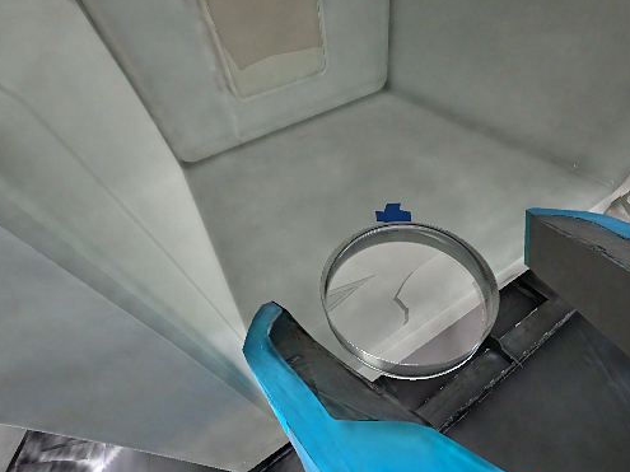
Does the clear petri dish seen at [402, 313] sit beyond the 80 millimeters mark from the camera? -> yes
What's the range from the camera to the spot at [190, 367] in millimeters? Number only. -> 73
Guess how far the spot at [241, 194] is from the lens. (in millimeters) Number only. -> 257
Work out how far the spot at [355, 155] is from the camera's viewpoint. (in millimeters) Number only. -> 271
The spot at [266, 353] and the spot at [607, 116]: how much farther off is the second one in millimeters? Number only. -> 99
